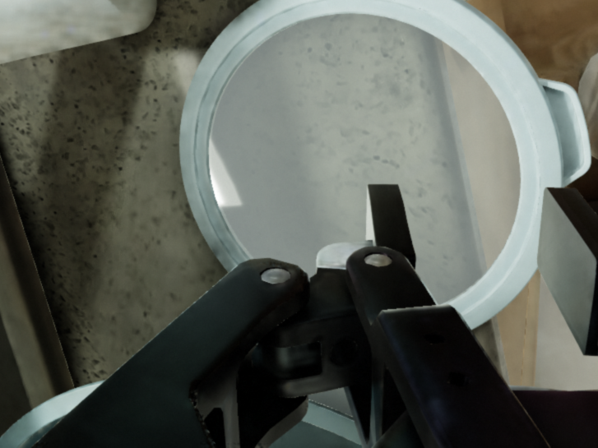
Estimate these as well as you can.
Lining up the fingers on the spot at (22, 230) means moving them 219 millimeters left and 110 millimeters down.
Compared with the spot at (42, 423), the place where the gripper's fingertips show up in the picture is higher.
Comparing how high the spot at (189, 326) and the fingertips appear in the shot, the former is lower.
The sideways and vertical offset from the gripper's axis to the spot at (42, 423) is 148 millimeters left and 122 millimeters down.
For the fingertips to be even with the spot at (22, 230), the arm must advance 208 millimeters.
